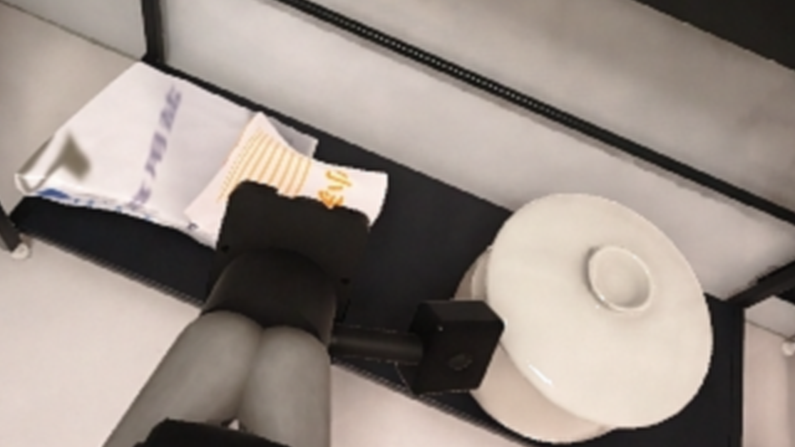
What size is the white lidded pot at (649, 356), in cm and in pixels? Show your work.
Actual span ≈ 13.6 cm
Opposite edges: (509, 221), (690, 401)
Span in the image = √((690 - 509)² + (401 - 221)²) = 255 px
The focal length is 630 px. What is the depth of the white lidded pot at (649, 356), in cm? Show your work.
Depth = focal length · actual span / span in the image = 630 · 13.6 / 255 = 33.6 cm
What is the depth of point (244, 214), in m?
0.285
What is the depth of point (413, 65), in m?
0.420
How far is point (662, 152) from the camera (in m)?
0.411
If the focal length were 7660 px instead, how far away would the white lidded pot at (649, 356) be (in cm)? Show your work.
Depth = focal length · actual span / span in the image = 7660 · 13.6 / 255 = 408.5 cm
